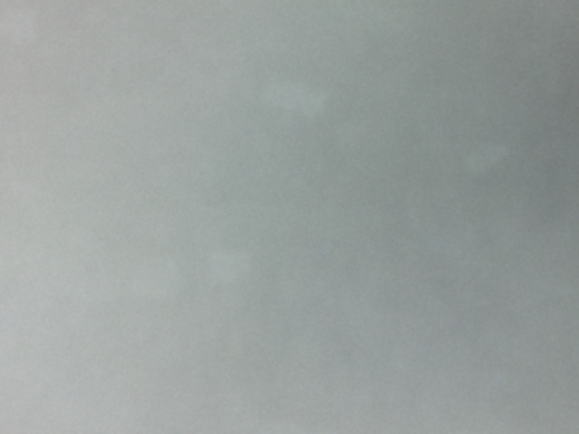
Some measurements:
Operator: Tell me how far into the scene the spot at pixel (215,374) sits, measured from the camera. In millimeters, please.
Robot: 416 mm
Operator: distance the spot at pixel (406,251) and the spot at pixel (368,3)
In millimeters, please.
Robot: 125 mm
Operator: How far into the scene is the spot at pixel (280,246), counting from the camera? In millimeters, please.
Robot: 433 mm
Operator: Find the distance between the spot at pixel (566,261) and the camera. In millimeters, please.
Robot: 417 mm
Operator: Work out how far the spot at pixel (566,261) is from the spot at pixel (281,55). In millimeters, please.
Robot: 160 mm
Operator: is the spot at pixel (28,190) closer than 740 mm to the camera
Return a boolean.
Robot: True
Operator: how far away is the spot at pixel (406,251) from the camera in this shot
In millimeters, please.
Robot: 426 mm
